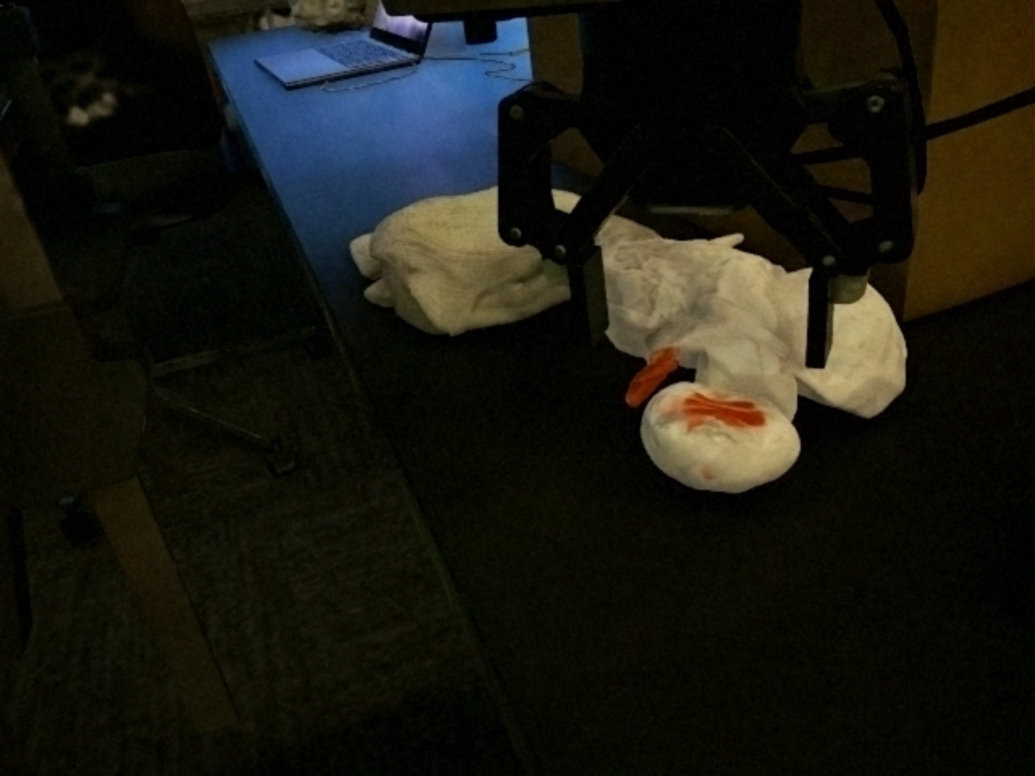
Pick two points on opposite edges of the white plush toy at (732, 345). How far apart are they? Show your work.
Real span ~ 12.0 cm
Edges: (635, 375), (884, 300)
Span in pixels = sqrt((884 - 635)**2 + (375 - 300)**2) = 260 px
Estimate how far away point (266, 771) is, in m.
1.19
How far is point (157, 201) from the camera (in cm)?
180.7
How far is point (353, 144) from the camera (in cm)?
100.8
